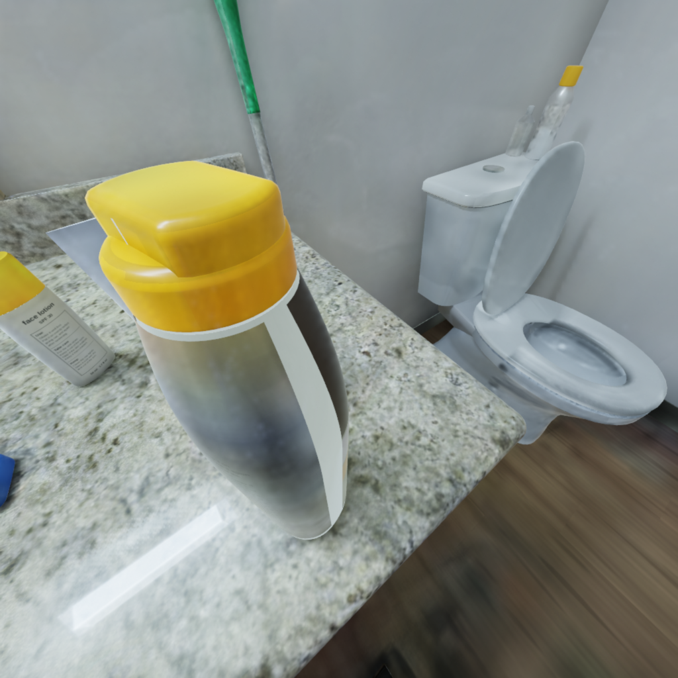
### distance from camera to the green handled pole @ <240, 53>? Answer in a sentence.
The camera is 360 millimetres from the green handled pole @ <240, 53>.

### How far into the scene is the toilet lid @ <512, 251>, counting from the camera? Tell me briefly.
About 732 millimetres.

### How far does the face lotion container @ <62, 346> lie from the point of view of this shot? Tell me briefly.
Around 221 millimetres.

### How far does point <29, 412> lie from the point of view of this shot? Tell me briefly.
Around 232 millimetres.

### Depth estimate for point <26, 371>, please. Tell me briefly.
Close to 262 millimetres.

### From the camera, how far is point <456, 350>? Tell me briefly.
Depth: 1106 millimetres.

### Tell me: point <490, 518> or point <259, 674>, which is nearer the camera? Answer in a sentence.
Point <259, 674> is nearer.

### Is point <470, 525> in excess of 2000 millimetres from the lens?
No.

